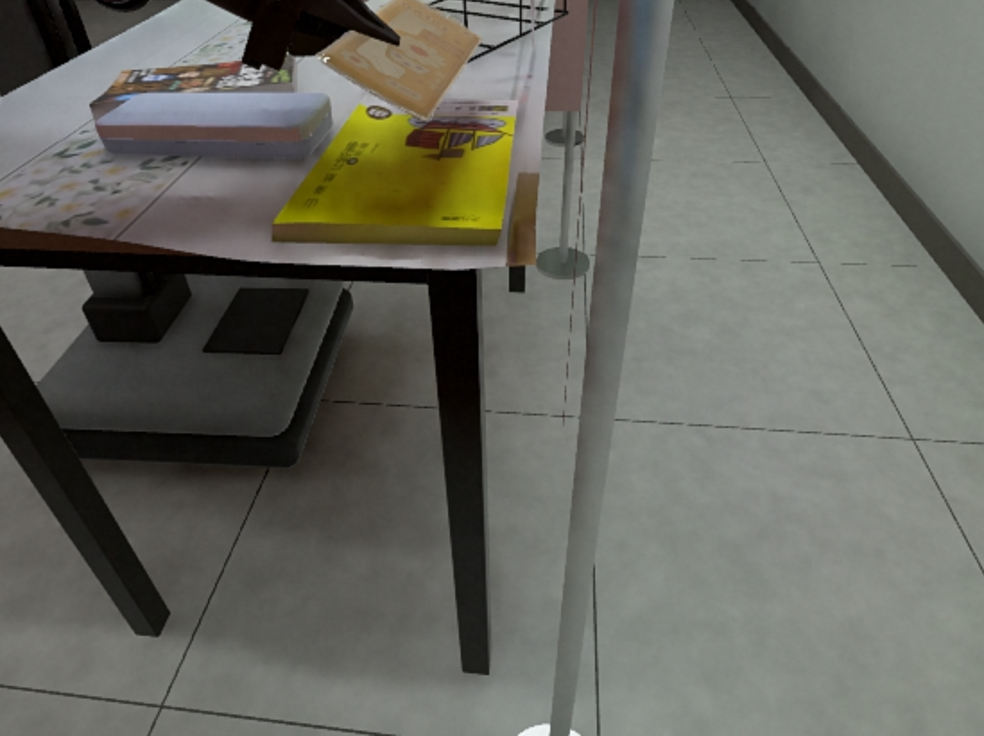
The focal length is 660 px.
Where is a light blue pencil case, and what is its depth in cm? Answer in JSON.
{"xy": [124, 126], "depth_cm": 59.3}
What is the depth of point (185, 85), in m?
0.720
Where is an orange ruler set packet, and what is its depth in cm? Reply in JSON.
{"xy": [438, 40], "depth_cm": 55.9}
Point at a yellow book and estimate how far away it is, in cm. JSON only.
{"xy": [432, 178], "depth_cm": 52.1}
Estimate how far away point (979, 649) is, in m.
0.944
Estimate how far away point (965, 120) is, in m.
1.625
